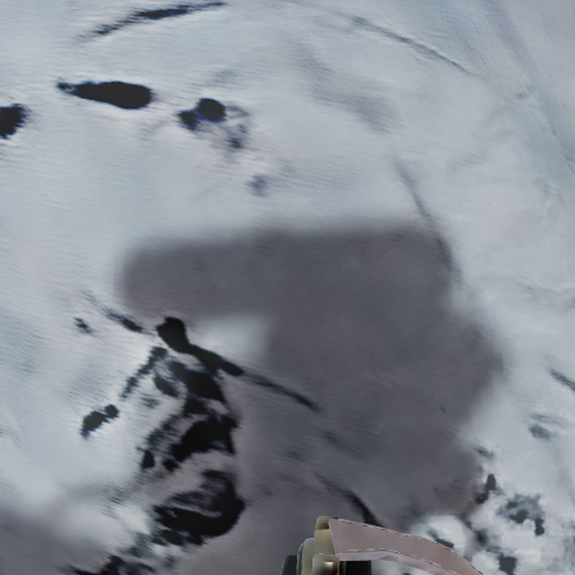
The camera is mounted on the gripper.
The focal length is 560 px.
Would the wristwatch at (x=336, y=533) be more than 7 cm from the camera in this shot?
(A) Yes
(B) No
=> A
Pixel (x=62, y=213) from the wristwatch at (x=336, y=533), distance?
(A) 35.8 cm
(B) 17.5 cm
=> B
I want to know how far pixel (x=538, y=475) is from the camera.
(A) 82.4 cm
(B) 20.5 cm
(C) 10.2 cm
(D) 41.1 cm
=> B
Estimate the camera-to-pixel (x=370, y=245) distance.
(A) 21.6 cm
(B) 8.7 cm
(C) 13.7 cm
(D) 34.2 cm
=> A
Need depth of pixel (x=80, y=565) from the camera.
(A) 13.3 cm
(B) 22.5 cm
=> B
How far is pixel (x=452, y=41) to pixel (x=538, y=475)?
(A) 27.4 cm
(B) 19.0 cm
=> B
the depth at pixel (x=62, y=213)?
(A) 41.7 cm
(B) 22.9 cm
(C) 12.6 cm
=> B
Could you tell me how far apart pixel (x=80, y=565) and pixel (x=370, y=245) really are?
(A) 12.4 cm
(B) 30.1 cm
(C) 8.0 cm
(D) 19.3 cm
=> D
